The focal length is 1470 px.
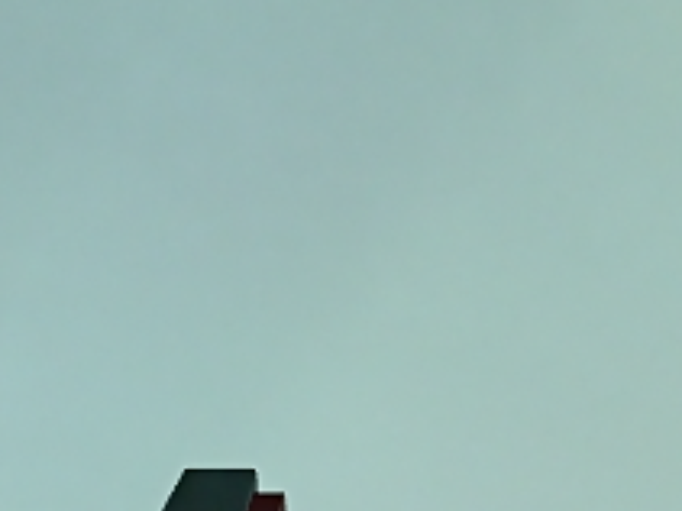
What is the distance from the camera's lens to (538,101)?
20.2 cm

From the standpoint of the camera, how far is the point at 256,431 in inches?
8.95

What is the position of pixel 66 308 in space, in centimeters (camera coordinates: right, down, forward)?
(-4.0, 0.8, 22.3)

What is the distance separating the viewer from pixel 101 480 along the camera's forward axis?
233 mm

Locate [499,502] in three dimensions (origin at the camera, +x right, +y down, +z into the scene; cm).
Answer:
(2.4, 3.8, 22.8)

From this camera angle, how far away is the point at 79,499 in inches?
9.26

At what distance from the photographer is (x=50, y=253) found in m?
0.22

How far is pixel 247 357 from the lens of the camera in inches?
8.77

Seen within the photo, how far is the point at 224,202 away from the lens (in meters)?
0.21

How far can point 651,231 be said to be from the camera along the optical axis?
20.8cm

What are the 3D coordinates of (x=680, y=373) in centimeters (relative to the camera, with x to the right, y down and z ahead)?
(5.0, 1.8, 21.6)

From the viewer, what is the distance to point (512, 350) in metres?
0.22
